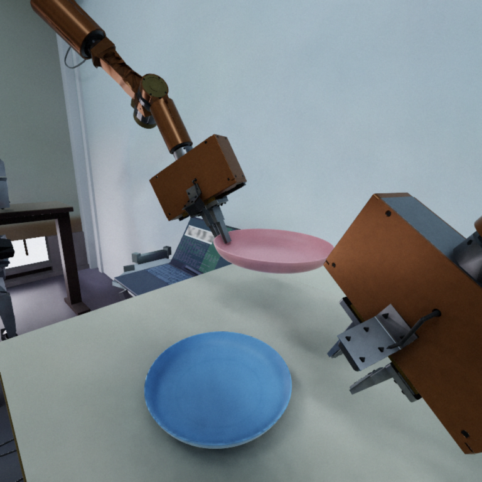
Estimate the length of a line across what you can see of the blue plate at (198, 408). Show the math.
Physical size ≈ 19.0 cm
Edges: (144, 390), (291, 390)
Apparent size = 291 - 144 = 147 px
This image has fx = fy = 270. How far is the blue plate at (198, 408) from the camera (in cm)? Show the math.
Depth = focal length × physical size / apparent size = 270 × 19.0 / 147 = 34.9 cm
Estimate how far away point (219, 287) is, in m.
0.686
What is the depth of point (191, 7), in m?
1.137
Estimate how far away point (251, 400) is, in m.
0.361
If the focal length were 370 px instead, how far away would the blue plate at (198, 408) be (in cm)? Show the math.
Depth = focal length × physical size / apparent size = 370 × 19.0 / 147 = 47.8 cm
